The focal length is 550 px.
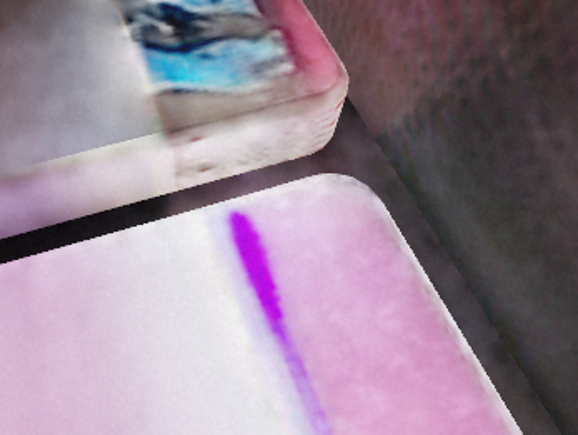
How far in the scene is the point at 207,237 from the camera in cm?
10.0

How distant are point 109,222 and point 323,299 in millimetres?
56

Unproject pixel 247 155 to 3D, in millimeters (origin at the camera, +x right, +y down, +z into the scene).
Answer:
(-10, -14, 127)

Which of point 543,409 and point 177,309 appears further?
point 543,409

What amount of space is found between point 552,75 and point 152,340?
76 millimetres

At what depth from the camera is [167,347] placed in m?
0.089

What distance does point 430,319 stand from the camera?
0.324 feet

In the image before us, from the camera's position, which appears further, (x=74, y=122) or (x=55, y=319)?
(x=74, y=122)

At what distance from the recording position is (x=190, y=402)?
0.086 metres

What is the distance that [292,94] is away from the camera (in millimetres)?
121

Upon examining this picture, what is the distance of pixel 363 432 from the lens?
88 mm

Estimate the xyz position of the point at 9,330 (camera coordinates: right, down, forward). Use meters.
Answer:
(-0.046, 0.019, 0.086)

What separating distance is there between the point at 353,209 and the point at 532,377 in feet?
0.164

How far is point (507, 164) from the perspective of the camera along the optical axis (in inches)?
4.22

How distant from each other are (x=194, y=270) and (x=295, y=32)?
67 millimetres

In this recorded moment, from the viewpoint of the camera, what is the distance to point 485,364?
0.122m

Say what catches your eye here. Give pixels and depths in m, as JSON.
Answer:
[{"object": "phone case", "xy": [137, 27], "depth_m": 0.126}]
